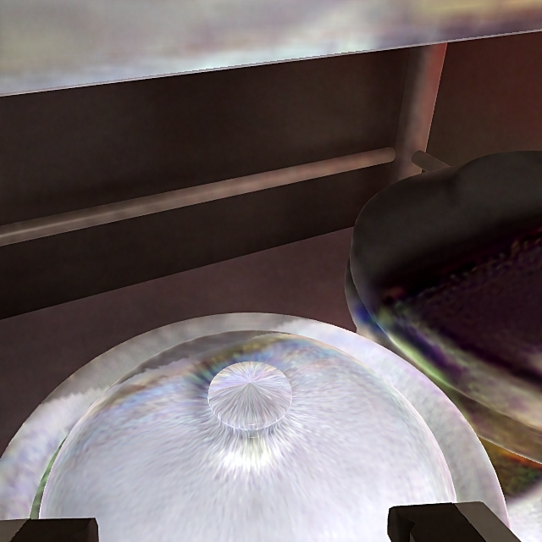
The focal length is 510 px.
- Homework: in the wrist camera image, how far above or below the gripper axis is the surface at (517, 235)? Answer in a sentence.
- In the gripper's frame, the surface at (517, 235) sits relative to its pointing line, up or down, at 5.5 centimeters up.
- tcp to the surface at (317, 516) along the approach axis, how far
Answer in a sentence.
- Ignoring sideways offset, the surface at (317, 516) is ahead of the fingertips along the gripper's pointing direction by 7.7 centimeters.
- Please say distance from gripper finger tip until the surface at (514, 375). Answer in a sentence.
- From the fingertips, the distance to the surface at (514, 375) comes to 17.7 centimeters.
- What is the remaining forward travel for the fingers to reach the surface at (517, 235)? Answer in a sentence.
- For the fingertips to be even with the surface at (517, 235), the arm must advance 16.4 centimeters.
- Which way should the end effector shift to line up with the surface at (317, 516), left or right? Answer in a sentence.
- The lateral correction needed for the surface at (317, 516) is to the right.
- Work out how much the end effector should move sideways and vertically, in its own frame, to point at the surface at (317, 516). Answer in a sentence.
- To center the surface at (317, 516) on the tool axis, the gripper moves 2.4 centimeters right and 3.7 centimeters down.
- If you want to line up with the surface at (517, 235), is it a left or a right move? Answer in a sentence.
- Compared with the jaws, the surface at (517, 235) is off to the right.
